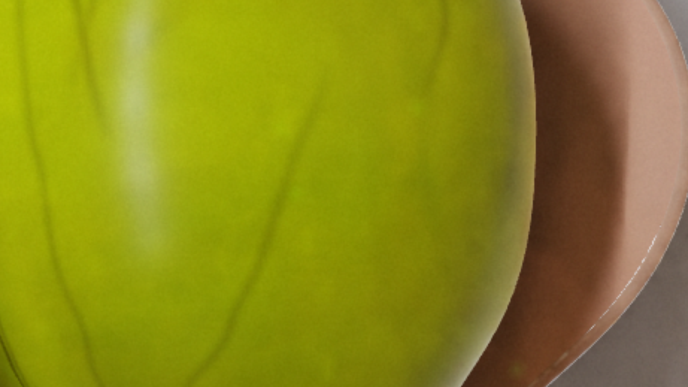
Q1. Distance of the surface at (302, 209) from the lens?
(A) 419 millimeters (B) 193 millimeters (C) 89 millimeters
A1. C

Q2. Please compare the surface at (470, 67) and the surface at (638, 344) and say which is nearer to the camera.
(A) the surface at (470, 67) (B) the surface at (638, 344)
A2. A

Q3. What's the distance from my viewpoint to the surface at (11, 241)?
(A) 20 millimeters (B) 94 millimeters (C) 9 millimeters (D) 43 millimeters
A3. B

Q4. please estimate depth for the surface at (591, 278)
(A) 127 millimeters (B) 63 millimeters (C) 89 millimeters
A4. A

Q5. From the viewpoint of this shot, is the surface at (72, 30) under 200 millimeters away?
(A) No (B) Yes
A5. B

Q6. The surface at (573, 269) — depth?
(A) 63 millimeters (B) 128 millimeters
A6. B

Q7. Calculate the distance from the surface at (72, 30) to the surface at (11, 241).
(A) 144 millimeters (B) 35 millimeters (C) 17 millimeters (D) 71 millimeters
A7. C

